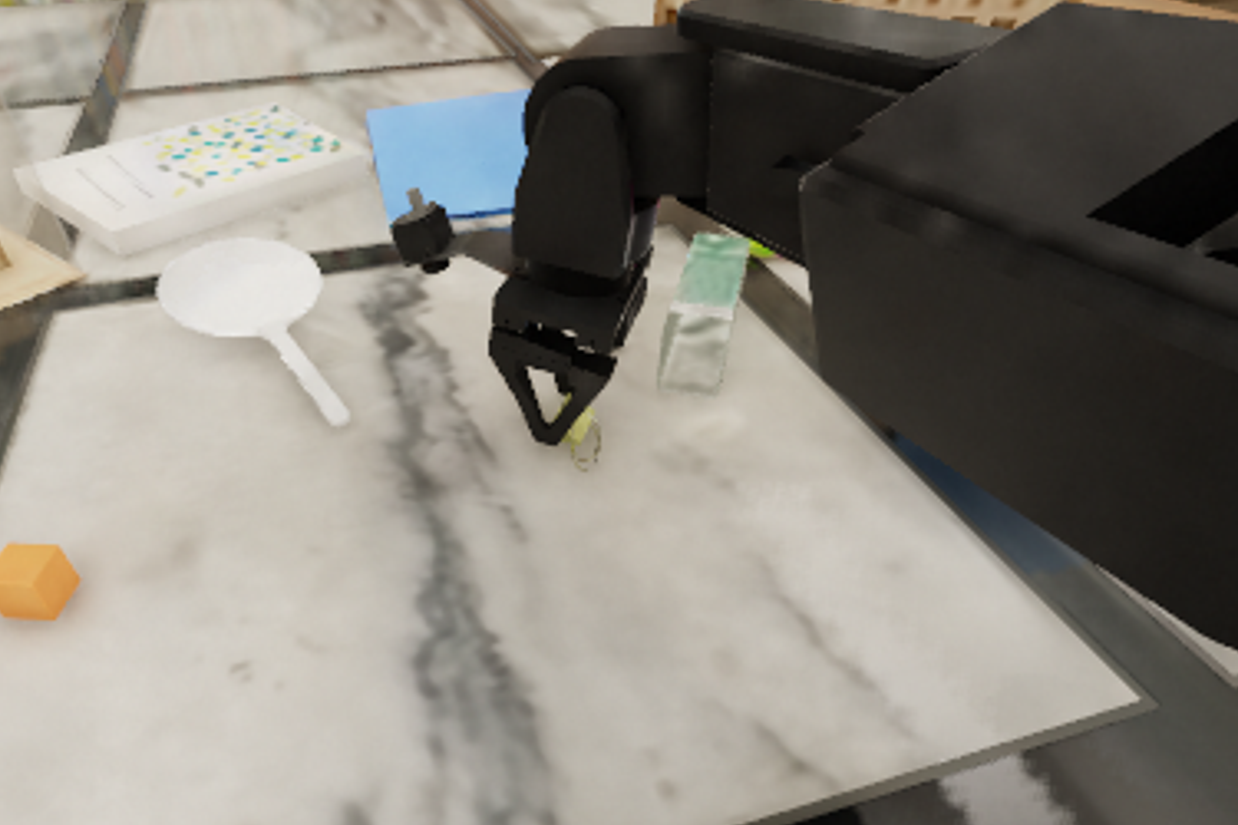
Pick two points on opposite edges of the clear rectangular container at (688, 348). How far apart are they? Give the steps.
True size: about 4.2 cm
Opposite edges: (670, 307), (735, 321)
Apparent size = sqrt((735 - 670)^2 + (321 - 307)^2) = 66 px
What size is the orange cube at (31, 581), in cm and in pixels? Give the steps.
True size: about 4.2 cm
Opposite edges: (0, 613), (62, 551)
Apparent size = sqrt((62 - 0)^2 + (613 - 551)^2) = 88 px
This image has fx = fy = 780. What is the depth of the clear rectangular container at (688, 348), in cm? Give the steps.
Distance = focal length * true size / apparent size = 780 * 4.2 / 66 = 49.6 cm
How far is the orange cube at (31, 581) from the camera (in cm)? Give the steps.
Distance = focal length * true size / apparent size = 780 * 4.2 / 88 = 37.2 cm
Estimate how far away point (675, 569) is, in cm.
40.5
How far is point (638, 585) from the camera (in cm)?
39.8
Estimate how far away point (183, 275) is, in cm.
58.7
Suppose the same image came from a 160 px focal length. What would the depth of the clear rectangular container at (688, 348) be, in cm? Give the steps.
Distance = focal length * true size / apparent size = 160 * 4.2 / 66 = 10.2 cm
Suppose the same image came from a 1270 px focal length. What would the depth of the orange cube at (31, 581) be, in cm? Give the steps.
Distance = focal length * true size / apparent size = 1270 * 4.2 / 88 = 60.6 cm
